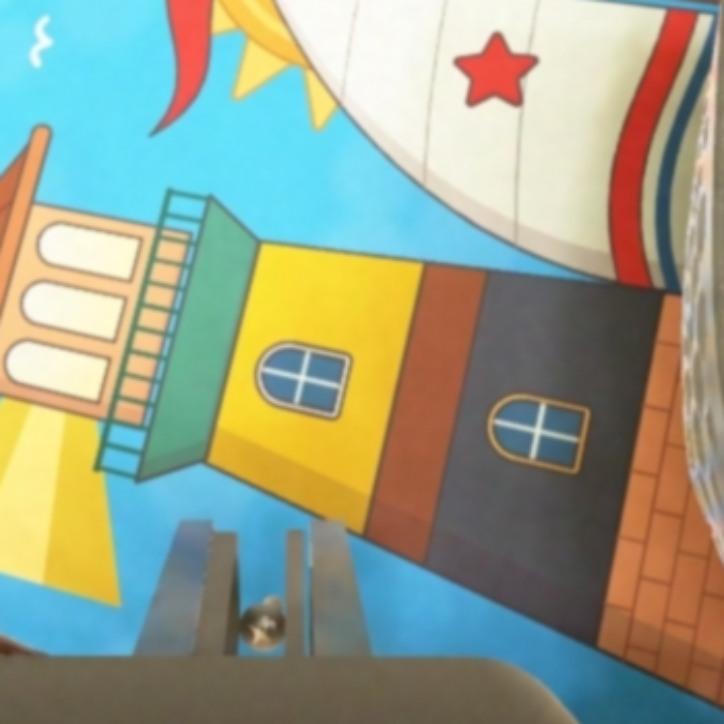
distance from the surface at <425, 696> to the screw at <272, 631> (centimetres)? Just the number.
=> 8.7
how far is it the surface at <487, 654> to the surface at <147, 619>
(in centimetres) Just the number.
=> 11.7
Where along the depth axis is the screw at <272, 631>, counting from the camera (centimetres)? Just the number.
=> 10.4
